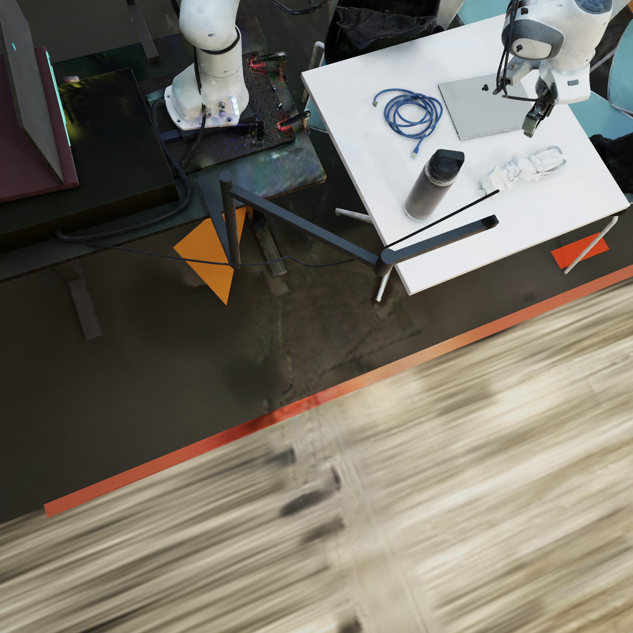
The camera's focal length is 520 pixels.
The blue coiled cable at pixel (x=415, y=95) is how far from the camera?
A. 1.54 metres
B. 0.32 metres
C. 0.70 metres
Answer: A. 1.54 metres
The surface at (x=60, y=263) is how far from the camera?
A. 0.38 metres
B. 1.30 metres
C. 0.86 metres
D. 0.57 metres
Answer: B. 1.30 metres
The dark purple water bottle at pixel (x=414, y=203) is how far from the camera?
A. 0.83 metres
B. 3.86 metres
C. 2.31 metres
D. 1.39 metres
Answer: D. 1.39 metres
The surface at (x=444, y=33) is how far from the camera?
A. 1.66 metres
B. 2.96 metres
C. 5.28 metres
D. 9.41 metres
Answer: A. 1.66 metres
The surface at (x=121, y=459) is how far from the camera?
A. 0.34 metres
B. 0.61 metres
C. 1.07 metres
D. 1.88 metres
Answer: D. 1.88 metres
